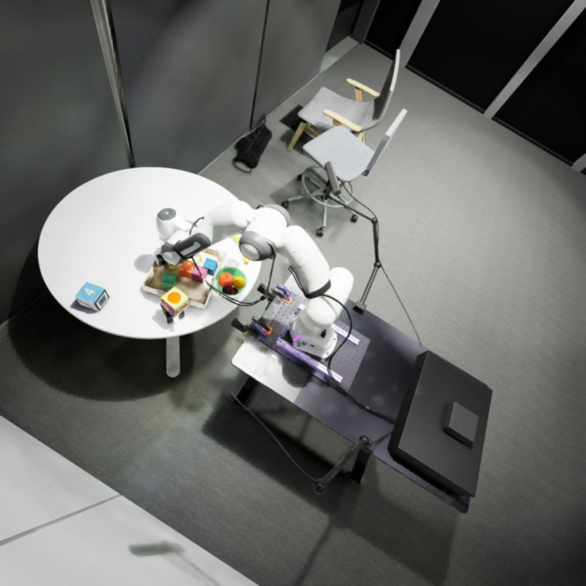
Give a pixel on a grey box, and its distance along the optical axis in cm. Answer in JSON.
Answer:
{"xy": [460, 416], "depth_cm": 131.7}

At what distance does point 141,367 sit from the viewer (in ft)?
6.388

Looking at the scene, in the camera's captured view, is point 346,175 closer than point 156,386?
No

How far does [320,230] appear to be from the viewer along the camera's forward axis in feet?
9.080

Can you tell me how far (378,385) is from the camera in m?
1.441

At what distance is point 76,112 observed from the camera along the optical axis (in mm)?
1494

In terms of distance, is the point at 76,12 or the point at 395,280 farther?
the point at 395,280

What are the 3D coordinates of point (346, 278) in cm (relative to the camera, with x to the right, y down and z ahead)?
(19.0, -5.0, 112.5)

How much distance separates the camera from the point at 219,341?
214.5cm

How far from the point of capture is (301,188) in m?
3.042

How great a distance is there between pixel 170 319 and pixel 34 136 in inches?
39.62

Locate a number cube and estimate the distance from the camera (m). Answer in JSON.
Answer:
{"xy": [92, 293], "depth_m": 1.273}

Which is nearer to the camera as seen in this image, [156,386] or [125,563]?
[125,563]

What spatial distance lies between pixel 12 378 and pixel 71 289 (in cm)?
88.7

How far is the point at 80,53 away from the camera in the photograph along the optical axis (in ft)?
4.462

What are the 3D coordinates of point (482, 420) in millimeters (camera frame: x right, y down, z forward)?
(830, 559, 1391)

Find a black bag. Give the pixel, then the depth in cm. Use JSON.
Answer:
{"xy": [246, 147], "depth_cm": 300.1}

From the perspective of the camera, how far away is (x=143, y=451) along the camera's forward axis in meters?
1.751

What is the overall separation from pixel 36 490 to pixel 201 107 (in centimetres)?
234.4

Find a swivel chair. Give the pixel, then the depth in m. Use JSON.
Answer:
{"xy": [335, 139], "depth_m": 2.509}

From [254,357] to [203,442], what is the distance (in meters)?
0.848

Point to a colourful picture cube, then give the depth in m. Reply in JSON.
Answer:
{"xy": [175, 307], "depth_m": 1.252}
